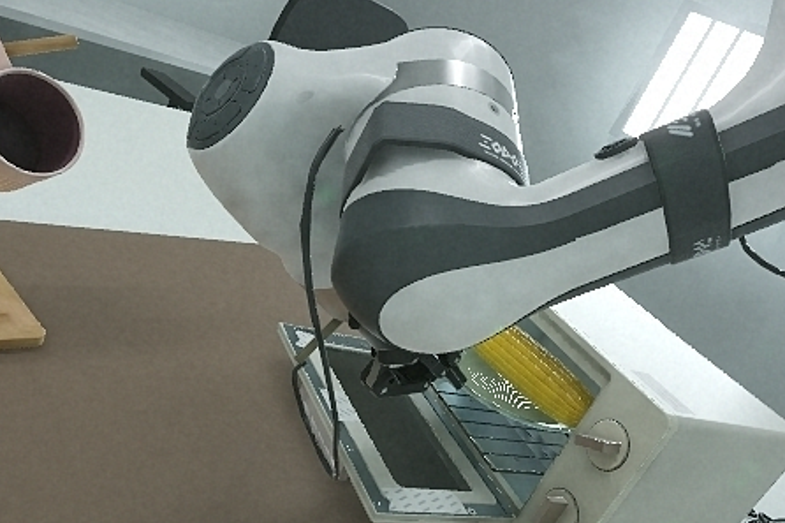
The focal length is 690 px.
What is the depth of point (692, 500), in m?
0.580
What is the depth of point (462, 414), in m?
0.749
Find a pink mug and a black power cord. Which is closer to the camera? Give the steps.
Pink mug: pixel (43, 127), depth ≈ 59.7 cm
Black power cord: pixel (762, 518), depth ≈ 90.5 cm
Depths: 59.7 < 90.5
Closer to the camera: pink mug
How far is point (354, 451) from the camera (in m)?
0.602
